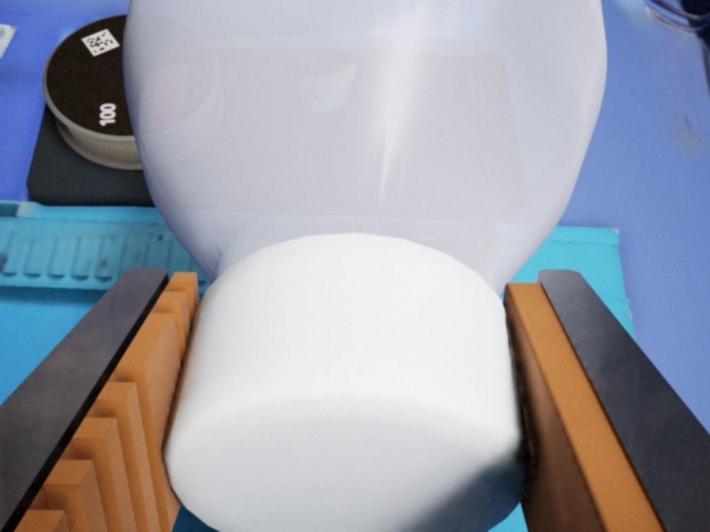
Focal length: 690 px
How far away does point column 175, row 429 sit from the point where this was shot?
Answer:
Around 0.051 m
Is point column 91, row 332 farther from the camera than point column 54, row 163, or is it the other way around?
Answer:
Point column 54, row 163
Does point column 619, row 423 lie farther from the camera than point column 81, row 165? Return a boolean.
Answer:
False
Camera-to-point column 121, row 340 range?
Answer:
Around 0.054 m
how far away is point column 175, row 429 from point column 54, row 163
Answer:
Around 0.169 m
